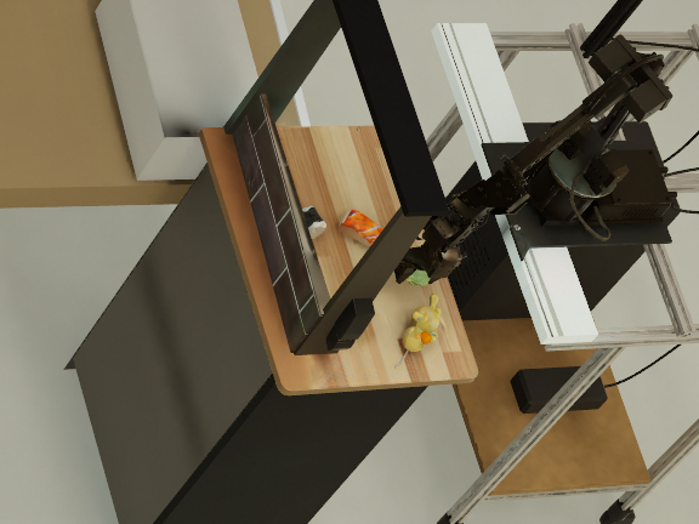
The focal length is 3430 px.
Input: Tell me how far into the scene the yellow plush toy at (421, 318) sits, measured from the camera. No need to be exact. Don't use digits.
Output: Four hundred forty-one centimetres
Input: What distance is the spot at pixel (323, 427) from the camera at? No need to be exact. Don't use digits.
Output: Four hundred fifty-five centimetres
Input: depth of the spot at pixel (481, 331)
No need to be exact. Don't use digits.
Output: Five hundred eight centimetres
Input: Along the viewing direction, how far away is the spot at pixel (341, 140)? No need to be exact. Don't use digits.
Output: Four hundred fifty-six centimetres
Input: What distance separates the spot at pixel (382, 283) from the camera? No need to be exact. Don't use digits.
Output: Four hundred twenty-three centimetres
Input: What's the distance from my viewpoint to the spot at pixel (119, 506)? No need to be exact. Don't use digits.
Output: Four hundred eighty centimetres
Input: Checking: how far is the spot at pixel (341, 422) from the yellow plush toy at (421, 318)? No need to be exact. Don't use digits.
Output: Twenty-three centimetres
Input: how far away is the spot at pixel (341, 422) from the camera in this shot
No need to be exact. Don't use digits.
Output: Four hundred fifty-five centimetres
